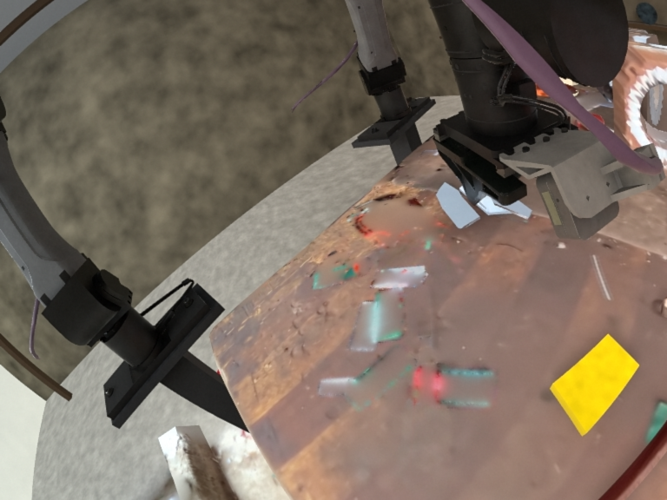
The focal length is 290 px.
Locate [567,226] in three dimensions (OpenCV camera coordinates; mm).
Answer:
(125, -13, 119)

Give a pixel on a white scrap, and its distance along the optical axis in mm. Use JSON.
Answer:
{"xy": [457, 208], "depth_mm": 273}

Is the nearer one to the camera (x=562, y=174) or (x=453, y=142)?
(x=562, y=174)

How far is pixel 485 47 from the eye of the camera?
0.405 ft

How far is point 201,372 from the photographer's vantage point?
1.140ft

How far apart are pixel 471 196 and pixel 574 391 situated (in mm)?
203

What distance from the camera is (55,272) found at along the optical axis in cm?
19.0

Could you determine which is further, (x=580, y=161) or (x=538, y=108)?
(x=538, y=108)

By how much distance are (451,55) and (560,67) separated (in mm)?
96

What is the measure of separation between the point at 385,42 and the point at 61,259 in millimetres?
540

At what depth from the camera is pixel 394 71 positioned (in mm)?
462

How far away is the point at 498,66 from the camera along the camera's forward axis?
129 millimetres

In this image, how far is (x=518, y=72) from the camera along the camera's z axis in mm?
129

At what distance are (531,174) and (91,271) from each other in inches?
15.57

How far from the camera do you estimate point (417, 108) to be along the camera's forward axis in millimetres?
553

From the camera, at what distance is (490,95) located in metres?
0.15

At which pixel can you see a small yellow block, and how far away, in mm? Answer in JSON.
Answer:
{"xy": [591, 380], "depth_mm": 105}

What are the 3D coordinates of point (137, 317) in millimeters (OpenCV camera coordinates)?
(-236, 81, 287)

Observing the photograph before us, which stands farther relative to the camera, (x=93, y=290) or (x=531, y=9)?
(x=93, y=290)
